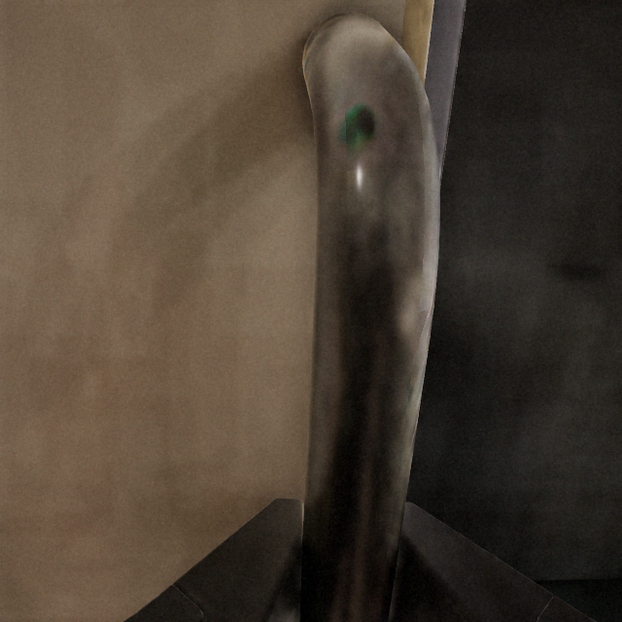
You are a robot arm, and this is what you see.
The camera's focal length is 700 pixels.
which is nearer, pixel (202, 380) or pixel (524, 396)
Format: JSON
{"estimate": "pixel (202, 380)"}
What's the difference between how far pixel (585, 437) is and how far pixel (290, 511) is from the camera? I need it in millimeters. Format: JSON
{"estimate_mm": 518}
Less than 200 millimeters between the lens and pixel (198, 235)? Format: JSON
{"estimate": true}
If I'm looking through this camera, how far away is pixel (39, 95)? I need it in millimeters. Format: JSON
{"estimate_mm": 90}
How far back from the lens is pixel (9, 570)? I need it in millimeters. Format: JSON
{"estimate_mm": 134}
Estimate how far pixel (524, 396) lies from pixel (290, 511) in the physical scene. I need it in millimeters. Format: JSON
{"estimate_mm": 524}
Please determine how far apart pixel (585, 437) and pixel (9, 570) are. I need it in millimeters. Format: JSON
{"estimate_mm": 566}
